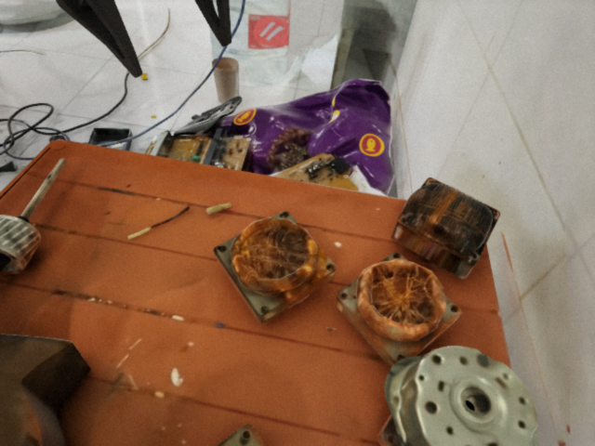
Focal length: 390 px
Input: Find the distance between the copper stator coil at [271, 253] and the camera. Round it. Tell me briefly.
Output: It's about 12 inches away.
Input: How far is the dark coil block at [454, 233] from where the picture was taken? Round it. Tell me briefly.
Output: 13 inches, roughly.
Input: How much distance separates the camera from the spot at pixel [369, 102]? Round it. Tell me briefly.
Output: Somewhere near 40 inches.
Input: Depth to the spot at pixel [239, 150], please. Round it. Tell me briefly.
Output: The camera is 36 inches from the spot at pixel [239, 150].
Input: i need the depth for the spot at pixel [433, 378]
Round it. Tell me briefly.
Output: Roughly 9 inches.
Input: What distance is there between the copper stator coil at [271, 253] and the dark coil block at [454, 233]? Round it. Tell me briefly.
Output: Straight line: 6 inches.
